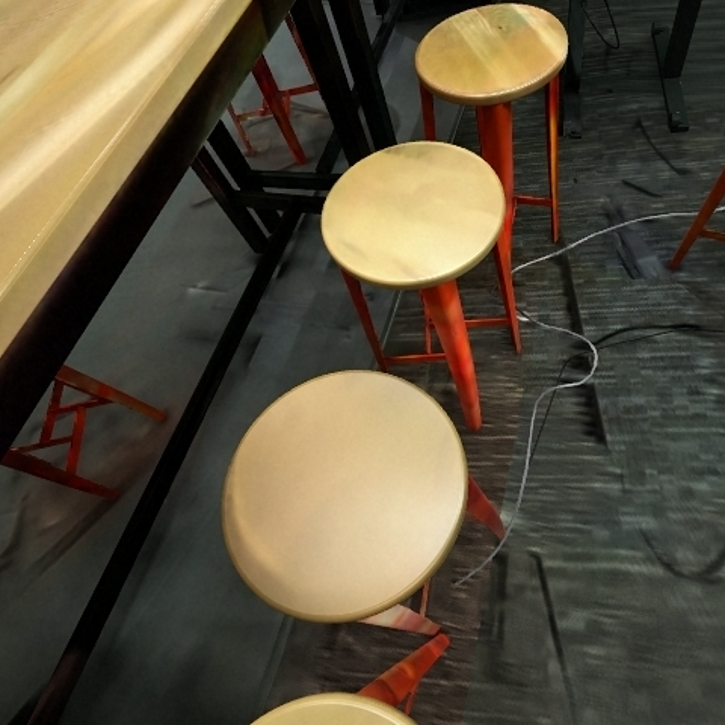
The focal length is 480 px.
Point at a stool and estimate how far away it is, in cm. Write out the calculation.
Location: (366, 515)
Edge pixels: (284, 614), (434, 400)
Size in the image = sqrt((434 - 284)^2 + (614 - 400)^2) = 261 px
True size: about 32.5 cm
Depth = focal length * true size / size in the image = 480 * 32.5 / 261 = 59.8 cm
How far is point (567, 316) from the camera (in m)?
1.45
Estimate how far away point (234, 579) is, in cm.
124.4
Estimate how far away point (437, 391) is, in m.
1.40
